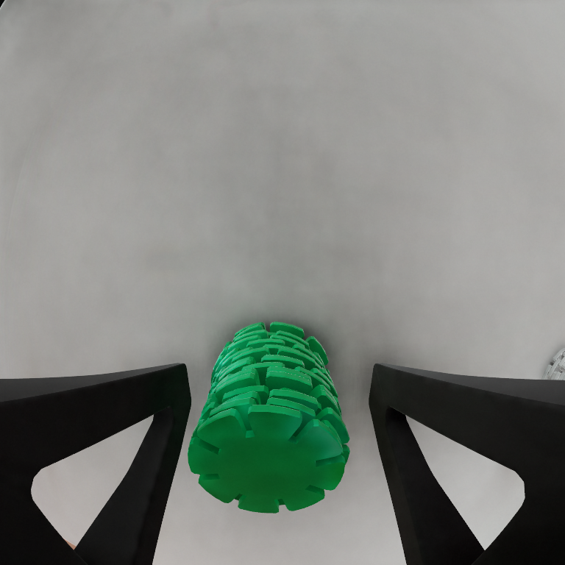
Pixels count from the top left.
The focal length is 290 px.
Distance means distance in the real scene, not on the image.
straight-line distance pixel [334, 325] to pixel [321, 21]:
10.2 cm
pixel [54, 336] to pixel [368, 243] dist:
12.3 cm
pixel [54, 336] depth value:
9.2 cm
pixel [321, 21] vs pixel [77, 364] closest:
pixel [321, 21]
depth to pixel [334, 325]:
8.8 cm
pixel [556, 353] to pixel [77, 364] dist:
21.0 cm
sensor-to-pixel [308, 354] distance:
7.5 cm
